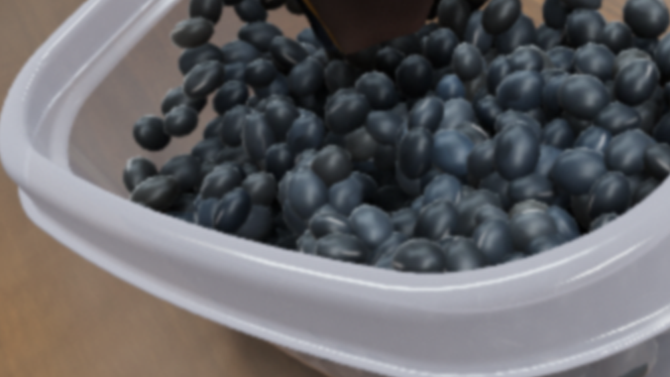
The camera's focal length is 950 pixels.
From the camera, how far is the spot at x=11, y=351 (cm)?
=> 27cm, roughly.
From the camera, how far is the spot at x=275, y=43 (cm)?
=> 24cm, roughly.
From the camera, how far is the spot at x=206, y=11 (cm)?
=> 23cm, roughly.
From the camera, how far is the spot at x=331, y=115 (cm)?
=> 21cm, roughly.
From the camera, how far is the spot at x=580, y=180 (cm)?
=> 17cm, roughly.
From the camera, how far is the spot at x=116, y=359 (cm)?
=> 25cm, roughly.
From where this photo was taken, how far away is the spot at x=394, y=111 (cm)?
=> It's 21cm away.
